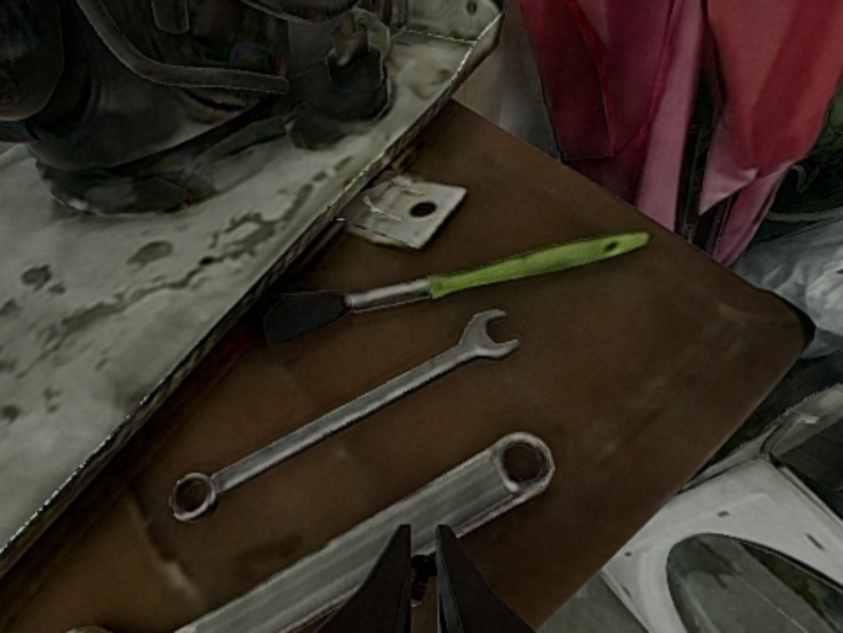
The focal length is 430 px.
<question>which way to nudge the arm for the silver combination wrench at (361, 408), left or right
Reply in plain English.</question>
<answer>Easy: left.</answer>
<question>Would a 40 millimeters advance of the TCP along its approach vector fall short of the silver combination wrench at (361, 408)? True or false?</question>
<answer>True</answer>
